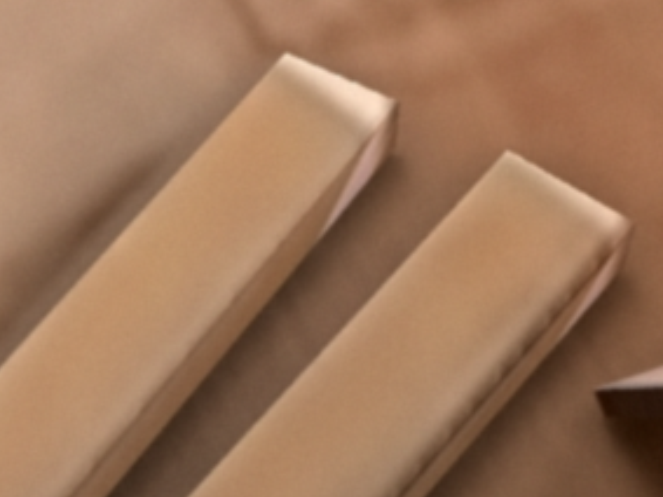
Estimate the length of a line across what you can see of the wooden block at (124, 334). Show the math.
Real size ~ 2.4 cm
Endpoints: (73, 288), (189, 394)
Apparent size = sqrt((189 - 73)**2 + (394 - 288)**2) = 157 px
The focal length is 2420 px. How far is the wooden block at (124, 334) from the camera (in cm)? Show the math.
Distance from the camera = focal length * real size / apparent size = 2420 * 2.4 / 157 = 37.0 cm
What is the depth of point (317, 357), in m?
0.346
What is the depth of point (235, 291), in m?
0.352
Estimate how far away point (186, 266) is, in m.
0.355
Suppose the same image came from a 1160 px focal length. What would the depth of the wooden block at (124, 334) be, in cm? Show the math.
Distance from the camera = focal length * real size / apparent size = 1160 * 2.4 / 157 = 17.7 cm
